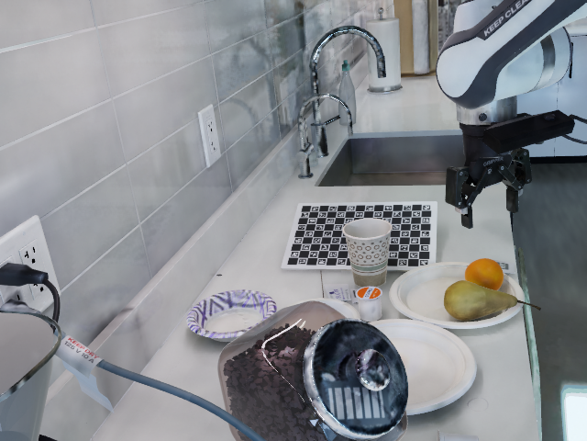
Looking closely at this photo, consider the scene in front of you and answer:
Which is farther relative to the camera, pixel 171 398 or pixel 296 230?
pixel 296 230

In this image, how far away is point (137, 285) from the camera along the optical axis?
3.314ft

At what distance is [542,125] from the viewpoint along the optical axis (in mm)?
884

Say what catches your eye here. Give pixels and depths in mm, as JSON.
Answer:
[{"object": "round black lid", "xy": [352, 363], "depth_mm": 666}, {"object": "green fruit", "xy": [481, 300], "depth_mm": 987}]

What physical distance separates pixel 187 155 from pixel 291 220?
37.9cm

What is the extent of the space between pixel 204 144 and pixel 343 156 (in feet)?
2.965

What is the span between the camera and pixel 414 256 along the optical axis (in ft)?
3.973

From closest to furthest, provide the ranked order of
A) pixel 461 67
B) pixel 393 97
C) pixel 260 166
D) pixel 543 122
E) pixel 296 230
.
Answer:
1. pixel 461 67
2. pixel 543 122
3. pixel 296 230
4. pixel 260 166
5. pixel 393 97

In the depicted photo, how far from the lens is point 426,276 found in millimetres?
1156

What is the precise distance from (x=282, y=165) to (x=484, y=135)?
88.3 cm

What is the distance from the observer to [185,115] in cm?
117.9

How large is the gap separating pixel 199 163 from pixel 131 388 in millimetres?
470

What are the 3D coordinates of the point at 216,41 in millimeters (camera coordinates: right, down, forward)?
(-162, -377, 1322)

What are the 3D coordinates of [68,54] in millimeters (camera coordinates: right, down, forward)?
(-301, -221, 836)

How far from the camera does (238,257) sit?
4.374 feet

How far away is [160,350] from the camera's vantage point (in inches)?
40.95

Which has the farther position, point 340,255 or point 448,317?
point 340,255

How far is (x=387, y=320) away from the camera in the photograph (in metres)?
1.008
